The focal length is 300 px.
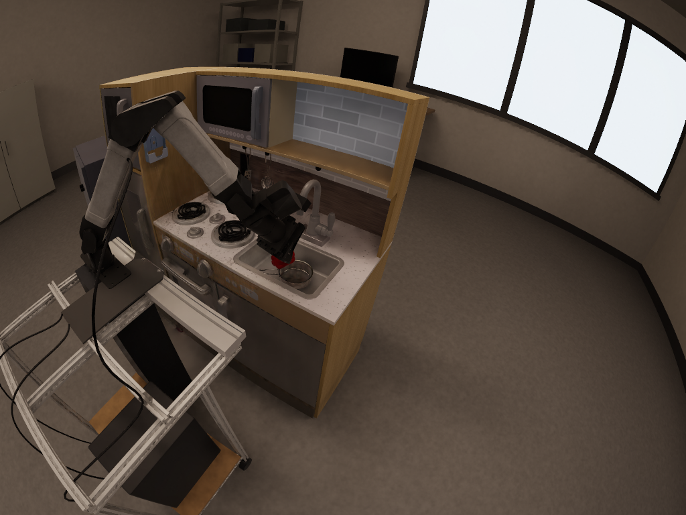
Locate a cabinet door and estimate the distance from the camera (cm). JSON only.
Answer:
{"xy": [297, 366], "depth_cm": 85.2}

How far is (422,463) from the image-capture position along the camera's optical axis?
922mm

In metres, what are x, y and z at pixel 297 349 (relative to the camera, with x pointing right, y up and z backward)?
(-0.127, -0.255, -0.797)

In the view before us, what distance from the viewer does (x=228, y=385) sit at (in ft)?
3.537

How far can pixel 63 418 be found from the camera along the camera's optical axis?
731 millimetres

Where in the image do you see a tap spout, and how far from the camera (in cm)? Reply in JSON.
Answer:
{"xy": [313, 182], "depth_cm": 74.2}

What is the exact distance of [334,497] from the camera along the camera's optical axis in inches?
31.39

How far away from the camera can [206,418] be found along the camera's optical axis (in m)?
0.950

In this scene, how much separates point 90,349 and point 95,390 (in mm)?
829

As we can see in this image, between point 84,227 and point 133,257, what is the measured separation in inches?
6.49

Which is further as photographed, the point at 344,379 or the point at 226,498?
the point at 344,379

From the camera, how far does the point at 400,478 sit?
0.873 meters

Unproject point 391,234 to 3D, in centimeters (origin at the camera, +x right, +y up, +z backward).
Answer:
(14.3, 6.8, -87.4)

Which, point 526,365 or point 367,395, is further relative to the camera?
point 526,365

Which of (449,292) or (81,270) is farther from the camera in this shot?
(449,292)

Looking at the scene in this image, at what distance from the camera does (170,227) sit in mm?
833

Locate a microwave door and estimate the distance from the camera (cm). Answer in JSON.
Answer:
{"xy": [240, 111], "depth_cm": 75.5}

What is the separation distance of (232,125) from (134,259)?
0.472 meters

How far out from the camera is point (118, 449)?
0.429 metres

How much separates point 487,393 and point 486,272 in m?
0.955
